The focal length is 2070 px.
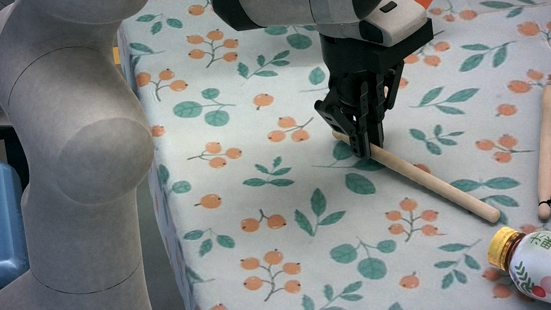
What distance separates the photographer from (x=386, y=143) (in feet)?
7.89

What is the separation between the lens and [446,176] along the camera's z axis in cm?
235.1

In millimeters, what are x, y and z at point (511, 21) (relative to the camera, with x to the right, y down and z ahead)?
(296, -167, 2594)

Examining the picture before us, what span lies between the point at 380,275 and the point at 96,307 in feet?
1.17

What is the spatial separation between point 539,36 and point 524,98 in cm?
13.2

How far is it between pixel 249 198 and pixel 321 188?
82 millimetres

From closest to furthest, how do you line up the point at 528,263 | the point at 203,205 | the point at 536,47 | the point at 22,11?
the point at 22,11
the point at 528,263
the point at 203,205
the point at 536,47

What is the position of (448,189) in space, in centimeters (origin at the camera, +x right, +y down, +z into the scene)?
(19.2, 3.9, 230.5)

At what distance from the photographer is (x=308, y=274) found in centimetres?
222.5

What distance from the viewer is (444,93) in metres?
2.48

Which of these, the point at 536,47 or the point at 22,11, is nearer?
the point at 22,11

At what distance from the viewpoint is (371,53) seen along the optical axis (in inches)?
87.33

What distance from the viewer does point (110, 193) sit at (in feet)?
6.03

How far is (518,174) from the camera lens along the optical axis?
92.43 inches

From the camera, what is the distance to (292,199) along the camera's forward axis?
232.8 centimetres

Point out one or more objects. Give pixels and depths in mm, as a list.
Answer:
- wooden stick (478, 209): 2281 mm

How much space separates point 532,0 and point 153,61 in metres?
0.49
